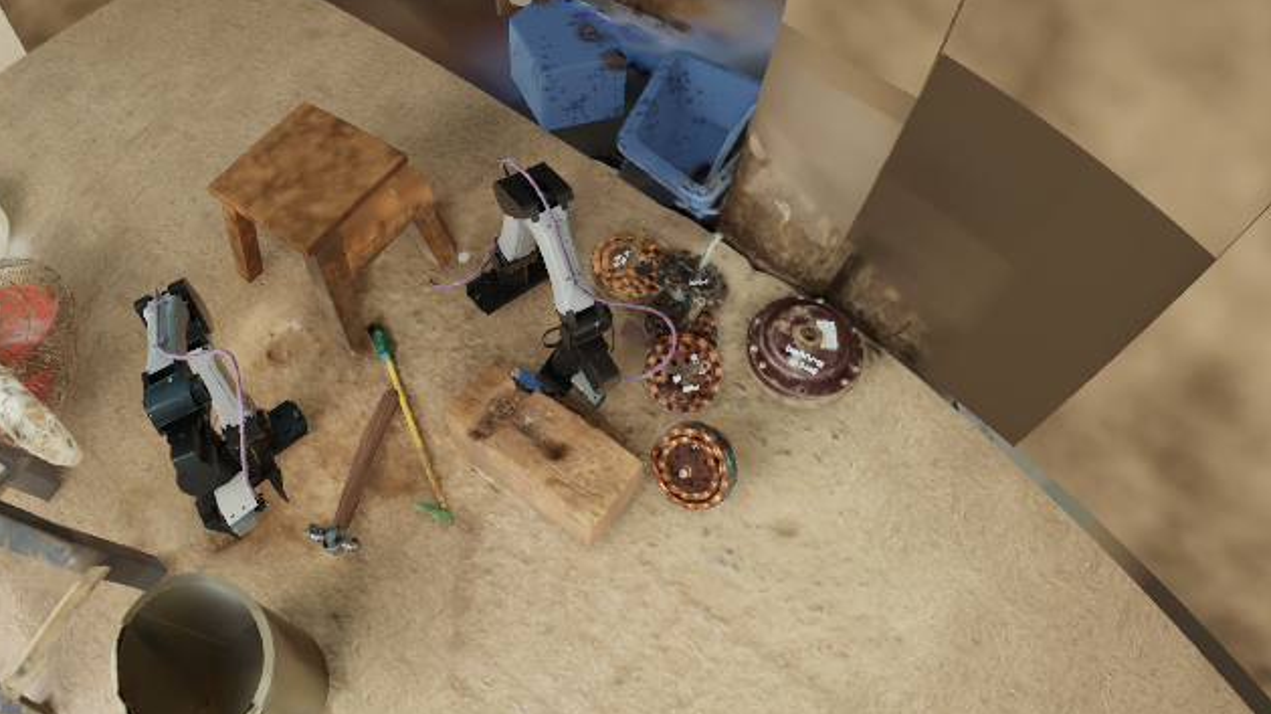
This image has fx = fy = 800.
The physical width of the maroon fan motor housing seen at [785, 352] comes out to twenty-five centimetres.
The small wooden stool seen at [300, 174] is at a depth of one hundred thirty-seven centimetres.
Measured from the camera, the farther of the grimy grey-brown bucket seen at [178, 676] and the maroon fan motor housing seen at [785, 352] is the maroon fan motor housing.
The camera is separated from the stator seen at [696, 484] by one hundred forty-five centimetres.
